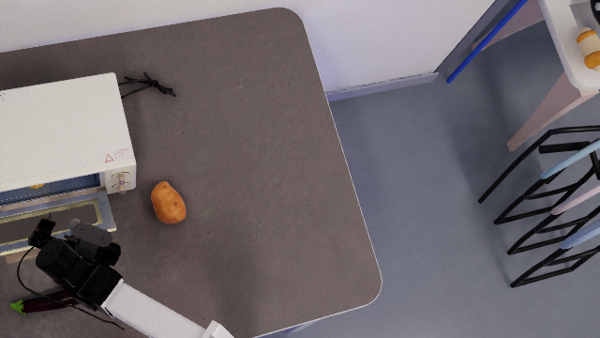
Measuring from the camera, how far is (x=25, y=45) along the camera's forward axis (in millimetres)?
1812

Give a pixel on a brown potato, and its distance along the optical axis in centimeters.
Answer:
[174,207], 171.7 centimeters

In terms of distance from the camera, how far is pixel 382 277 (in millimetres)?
2614

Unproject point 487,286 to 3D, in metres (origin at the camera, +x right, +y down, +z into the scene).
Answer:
(0.644, 0.403, 2.680)

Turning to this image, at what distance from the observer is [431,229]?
270.2 cm

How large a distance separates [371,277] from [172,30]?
76.3 centimetres

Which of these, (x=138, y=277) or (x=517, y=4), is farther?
(x=517, y=4)

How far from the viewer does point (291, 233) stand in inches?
71.36

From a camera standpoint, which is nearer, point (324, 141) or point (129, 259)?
point (129, 259)

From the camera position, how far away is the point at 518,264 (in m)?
2.729

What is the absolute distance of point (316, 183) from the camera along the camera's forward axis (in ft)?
6.111

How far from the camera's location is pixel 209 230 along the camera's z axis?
5.824 feet

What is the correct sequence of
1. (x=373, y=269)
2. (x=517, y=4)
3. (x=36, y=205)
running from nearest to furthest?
(x=36, y=205) → (x=373, y=269) → (x=517, y=4)

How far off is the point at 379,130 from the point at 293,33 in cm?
88.0

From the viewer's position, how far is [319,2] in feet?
6.687

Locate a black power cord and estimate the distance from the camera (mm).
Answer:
(164, 90), 1805 mm

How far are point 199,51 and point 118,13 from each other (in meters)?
0.215

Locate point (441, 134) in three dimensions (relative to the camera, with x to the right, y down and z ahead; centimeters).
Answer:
(50.9, -12.3, 282.2)

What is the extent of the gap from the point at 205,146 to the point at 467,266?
4.032 ft
